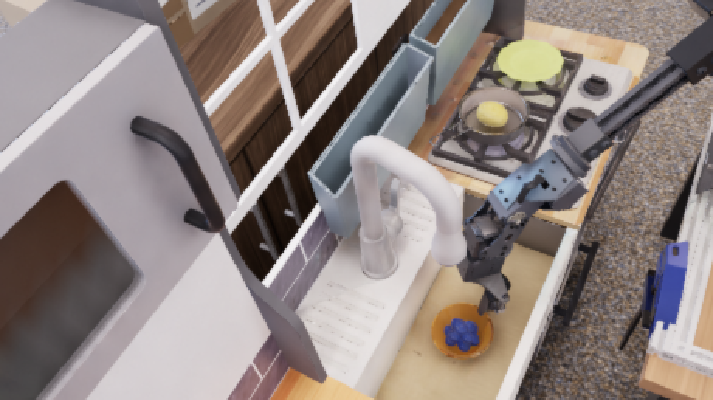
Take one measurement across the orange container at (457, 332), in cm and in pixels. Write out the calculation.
Actual size: about 8.0 cm
Edges: (435, 344), (489, 317)
Size in the image = sqrt((489 - 435)^2 + (344 - 317)^2) = 60 px
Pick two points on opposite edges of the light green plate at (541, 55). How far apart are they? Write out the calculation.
Actual size: about 9.8 cm
Edges: (497, 61), (563, 61)
Size in the image = 563 - 497 = 66 px
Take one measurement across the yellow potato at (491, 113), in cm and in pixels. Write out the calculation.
Actual size: about 4.4 cm
Edges: (477, 110), (508, 118)
Size in the image = sqrt((508 - 477)^2 + (118 - 110)^2) = 32 px
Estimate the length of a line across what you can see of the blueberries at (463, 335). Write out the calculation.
Actual size: about 4.7 cm
Edges: (443, 330), (478, 339)
Size in the image = sqrt((478 - 443)^2 + (339 - 330)^2) = 36 px
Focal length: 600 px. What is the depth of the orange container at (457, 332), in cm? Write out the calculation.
Distance = focal length * actual size / size in the image = 600 * 8.0 / 60 = 80.0 cm
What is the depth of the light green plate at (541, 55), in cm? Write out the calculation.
Distance = focal length * actual size / size in the image = 600 * 9.8 / 66 = 89.1 cm
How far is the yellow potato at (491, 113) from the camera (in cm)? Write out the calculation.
Distance = focal length * actual size / size in the image = 600 * 4.4 / 32 = 82.5 cm
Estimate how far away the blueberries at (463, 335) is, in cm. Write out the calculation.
Distance = focal length * actual size / size in the image = 600 * 4.7 / 36 = 78.3 cm
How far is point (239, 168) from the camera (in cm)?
79.6
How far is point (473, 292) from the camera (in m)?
0.84
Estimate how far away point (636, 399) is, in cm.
115.5
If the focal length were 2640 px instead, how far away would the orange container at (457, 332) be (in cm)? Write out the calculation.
Distance = focal length * actual size / size in the image = 2640 * 8.0 / 60 = 352.0 cm
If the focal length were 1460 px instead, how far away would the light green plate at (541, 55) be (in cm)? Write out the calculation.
Distance = focal length * actual size / size in the image = 1460 * 9.8 / 66 = 216.8 cm
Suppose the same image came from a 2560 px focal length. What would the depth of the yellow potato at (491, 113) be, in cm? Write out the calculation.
Distance = focal length * actual size / size in the image = 2560 * 4.4 / 32 = 352.0 cm
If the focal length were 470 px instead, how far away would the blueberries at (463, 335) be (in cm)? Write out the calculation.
Distance = focal length * actual size / size in the image = 470 * 4.7 / 36 = 61.4 cm
